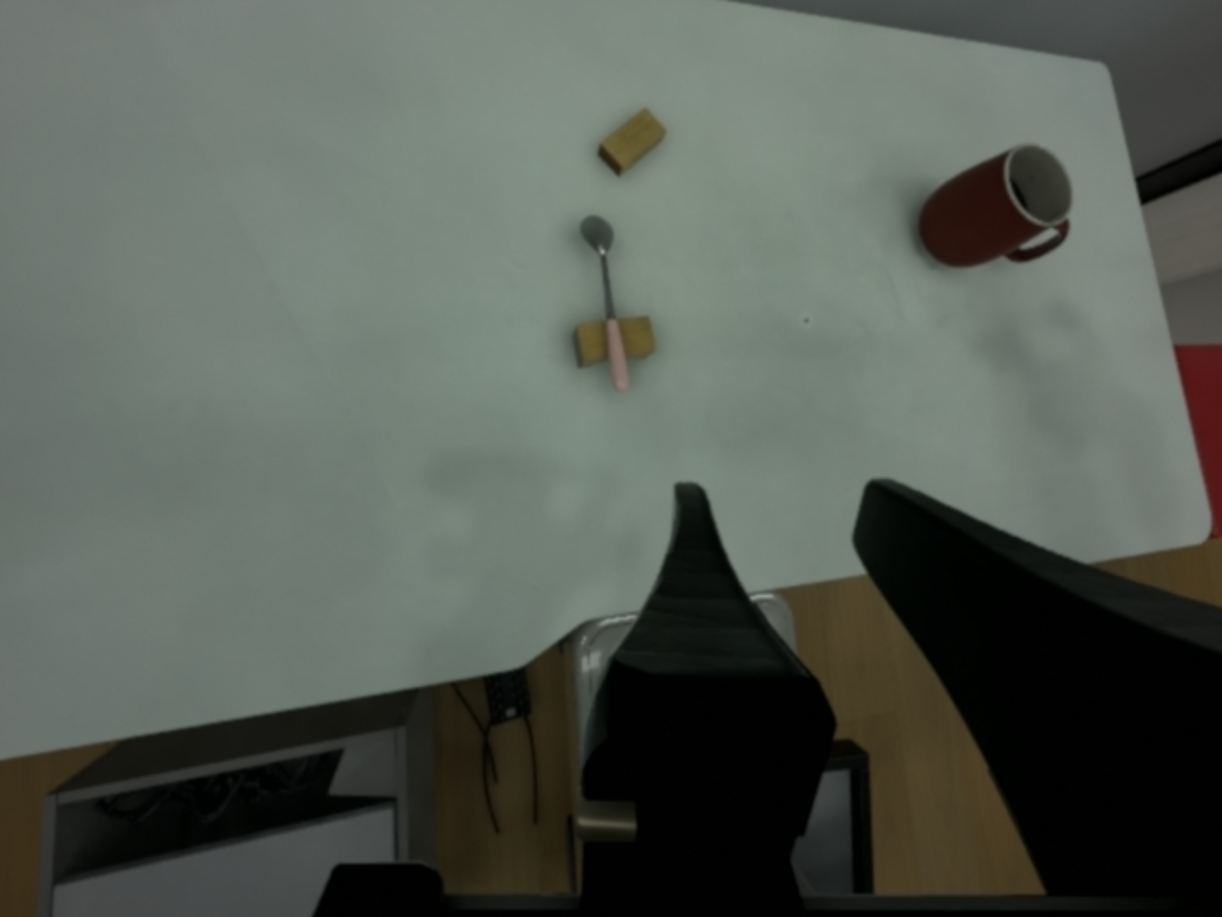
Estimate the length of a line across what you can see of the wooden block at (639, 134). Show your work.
Physical span ≈ 6.1 cm
Edges: (606, 162), (658, 119)
Span in pixels = √((658 − 606)² + (162 − 119)²) = 67 px
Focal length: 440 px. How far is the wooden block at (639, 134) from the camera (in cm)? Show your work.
Distance from the camera = focal length × physical span ÷ span in pixels = 440 × 6.1 ÷ 67 = 40.1 cm
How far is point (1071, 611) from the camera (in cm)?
6.4
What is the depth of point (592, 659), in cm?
70.2
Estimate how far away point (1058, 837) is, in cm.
6.6
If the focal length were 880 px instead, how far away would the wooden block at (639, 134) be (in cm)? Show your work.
Distance from the camera = focal length × physical span ÷ span in pixels = 880 × 6.1 ÷ 67 = 80.1 cm
